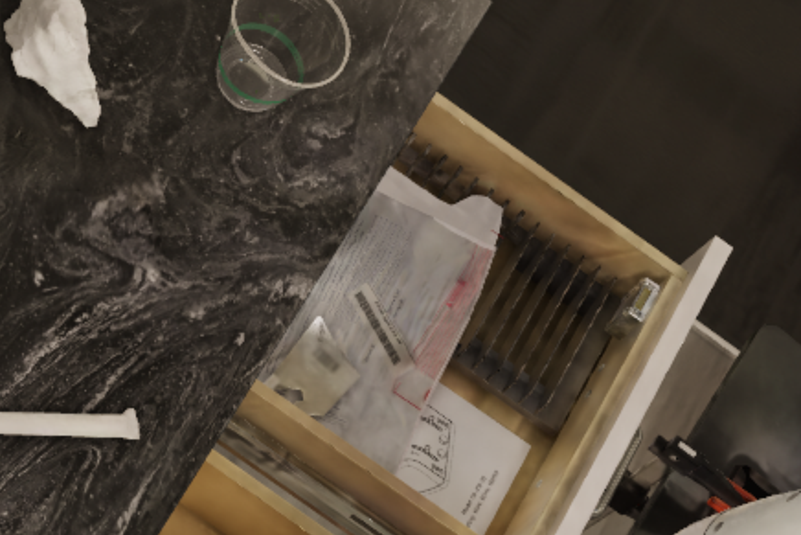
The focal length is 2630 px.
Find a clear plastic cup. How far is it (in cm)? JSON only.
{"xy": [256, 70], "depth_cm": 199.5}
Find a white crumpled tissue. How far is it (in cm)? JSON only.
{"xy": [43, 48], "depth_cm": 196.9}
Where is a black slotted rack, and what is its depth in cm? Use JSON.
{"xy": [473, 359], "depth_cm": 222.5}
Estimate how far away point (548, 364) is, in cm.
226.3
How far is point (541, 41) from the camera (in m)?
3.299
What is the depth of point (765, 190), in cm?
333.9
